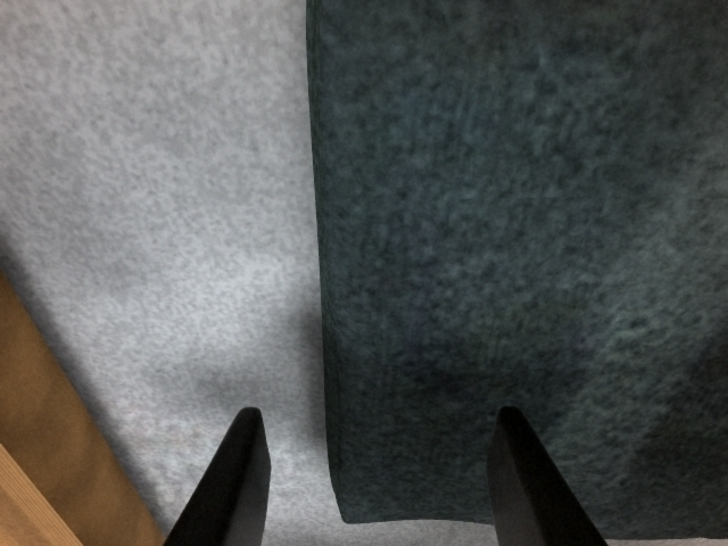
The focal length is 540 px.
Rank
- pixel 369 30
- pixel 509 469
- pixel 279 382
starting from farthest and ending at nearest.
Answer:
pixel 279 382
pixel 509 469
pixel 369 30

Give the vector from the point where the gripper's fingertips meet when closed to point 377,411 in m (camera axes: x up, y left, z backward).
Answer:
(0.002, -0.002, -0.020)

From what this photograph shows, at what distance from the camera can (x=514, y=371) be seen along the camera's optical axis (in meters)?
0.112

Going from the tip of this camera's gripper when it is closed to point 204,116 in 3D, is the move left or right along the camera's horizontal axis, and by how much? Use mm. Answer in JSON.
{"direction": "left", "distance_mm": 30}

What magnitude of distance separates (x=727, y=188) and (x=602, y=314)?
0.030m

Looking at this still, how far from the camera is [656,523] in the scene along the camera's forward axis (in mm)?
152

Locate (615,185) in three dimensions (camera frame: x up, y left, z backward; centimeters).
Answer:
(1.4, -4.0, -8.7)

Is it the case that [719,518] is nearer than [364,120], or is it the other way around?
[364,120]

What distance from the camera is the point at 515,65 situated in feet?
0.250

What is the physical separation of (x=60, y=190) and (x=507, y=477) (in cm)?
10.1

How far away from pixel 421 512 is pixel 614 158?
11.5 centimetres

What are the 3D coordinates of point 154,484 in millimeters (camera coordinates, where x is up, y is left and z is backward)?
(-67, 67, -173)

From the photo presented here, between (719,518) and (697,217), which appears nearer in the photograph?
(697,217)

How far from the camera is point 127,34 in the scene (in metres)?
0.091

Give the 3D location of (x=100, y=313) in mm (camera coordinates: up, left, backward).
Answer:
(-10, 62, -128)

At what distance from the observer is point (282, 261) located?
11.9 cm

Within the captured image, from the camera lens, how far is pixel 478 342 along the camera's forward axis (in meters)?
0.107

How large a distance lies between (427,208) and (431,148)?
10 millimetres

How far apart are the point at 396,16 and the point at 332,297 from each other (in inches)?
2.03

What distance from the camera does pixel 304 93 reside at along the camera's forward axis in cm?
9.7

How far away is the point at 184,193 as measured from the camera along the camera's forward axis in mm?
109

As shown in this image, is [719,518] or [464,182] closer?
[464,182]

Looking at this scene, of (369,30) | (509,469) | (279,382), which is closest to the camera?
(369,30)

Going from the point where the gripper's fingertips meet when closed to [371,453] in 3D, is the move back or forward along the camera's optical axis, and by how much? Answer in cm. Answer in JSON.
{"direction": "forward", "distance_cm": 3.3}

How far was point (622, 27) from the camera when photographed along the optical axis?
0.073 m

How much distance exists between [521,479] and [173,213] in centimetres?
8.3

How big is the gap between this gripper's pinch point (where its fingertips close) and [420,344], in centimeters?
2.3
